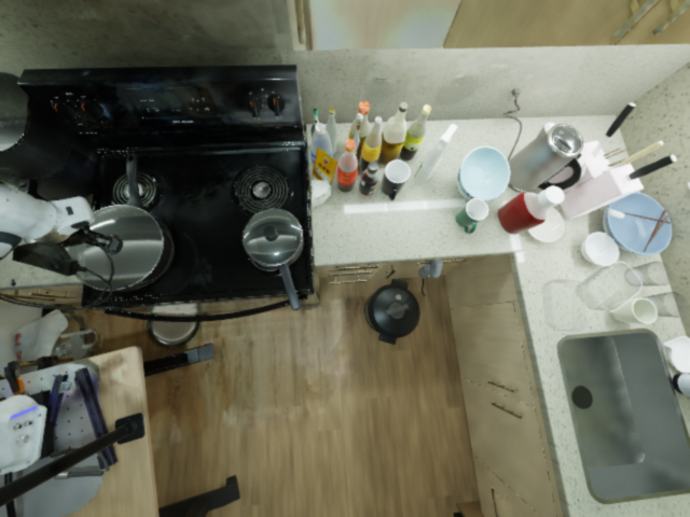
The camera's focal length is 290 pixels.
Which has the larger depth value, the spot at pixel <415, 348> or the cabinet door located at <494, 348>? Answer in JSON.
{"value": "spot at pixel <415, 348>"}
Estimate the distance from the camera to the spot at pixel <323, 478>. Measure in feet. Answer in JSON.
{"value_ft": 5.5}
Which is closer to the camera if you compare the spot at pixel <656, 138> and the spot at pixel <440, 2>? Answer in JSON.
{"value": "spot at pixel <440, 2>"}
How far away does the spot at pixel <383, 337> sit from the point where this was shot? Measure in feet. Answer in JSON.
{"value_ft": 5.3}
